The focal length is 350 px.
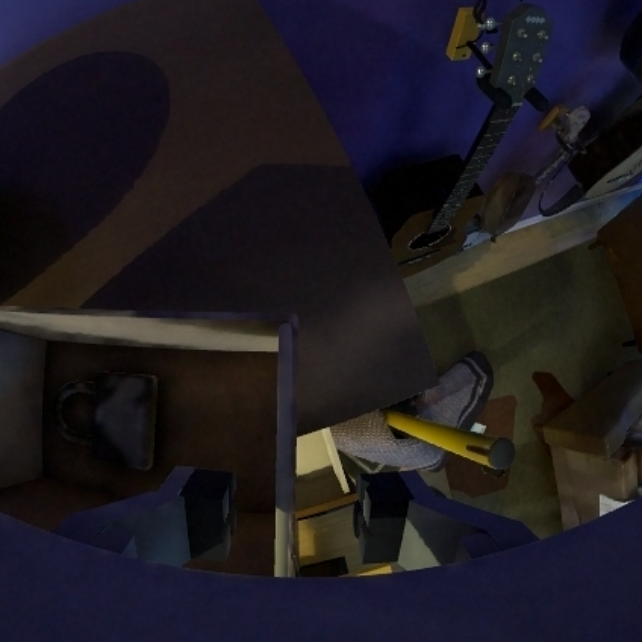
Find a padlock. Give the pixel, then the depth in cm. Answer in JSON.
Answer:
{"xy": [129, 415], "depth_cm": 13.8}

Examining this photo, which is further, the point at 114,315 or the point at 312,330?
the point at 312,330

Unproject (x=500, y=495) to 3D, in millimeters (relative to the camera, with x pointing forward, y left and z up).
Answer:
(1565, -960, -926)

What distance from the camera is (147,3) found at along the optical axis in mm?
207

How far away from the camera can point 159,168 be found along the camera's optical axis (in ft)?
0.569

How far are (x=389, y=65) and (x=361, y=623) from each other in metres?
0.615

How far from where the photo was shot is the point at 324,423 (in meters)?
0.157

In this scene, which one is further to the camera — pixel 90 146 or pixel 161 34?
pixel 161 34

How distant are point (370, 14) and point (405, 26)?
66 millimetres

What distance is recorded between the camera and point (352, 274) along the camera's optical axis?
0.170m

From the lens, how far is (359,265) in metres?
0.171

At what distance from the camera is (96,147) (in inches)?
6.84

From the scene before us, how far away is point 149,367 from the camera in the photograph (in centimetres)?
15.2

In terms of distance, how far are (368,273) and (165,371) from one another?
0.108 metres

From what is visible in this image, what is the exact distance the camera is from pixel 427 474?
5.166 ft

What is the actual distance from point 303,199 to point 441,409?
1.545 m

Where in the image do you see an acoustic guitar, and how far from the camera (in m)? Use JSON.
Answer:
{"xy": [418, 217], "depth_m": 0.701}

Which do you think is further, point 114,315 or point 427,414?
point 427,414

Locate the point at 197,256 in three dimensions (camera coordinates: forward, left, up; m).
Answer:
(0.166, 0.061, 0.032)
